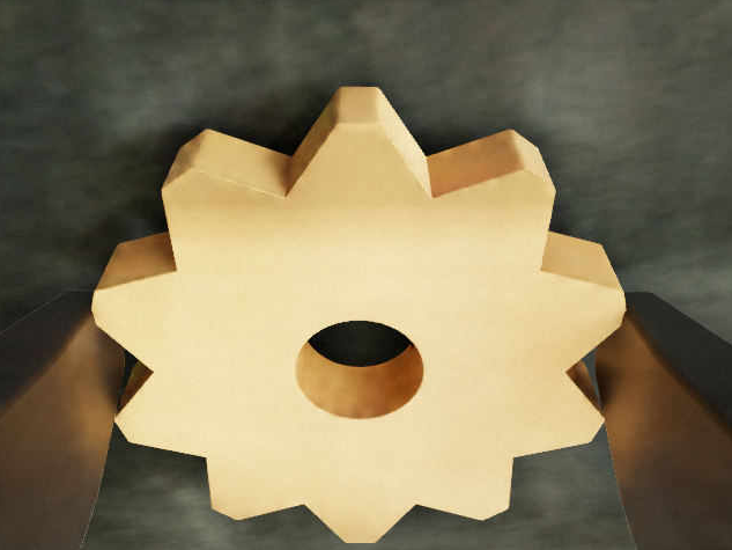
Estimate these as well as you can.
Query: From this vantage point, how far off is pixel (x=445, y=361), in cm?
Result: 7.9 cm
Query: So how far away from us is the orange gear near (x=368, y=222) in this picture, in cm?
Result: 7.1 cm
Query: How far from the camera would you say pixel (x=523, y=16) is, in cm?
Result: 7.7 cm
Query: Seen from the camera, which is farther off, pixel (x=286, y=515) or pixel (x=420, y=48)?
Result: pixel (x=286, y=515)
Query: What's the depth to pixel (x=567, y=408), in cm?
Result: 8.3 cm
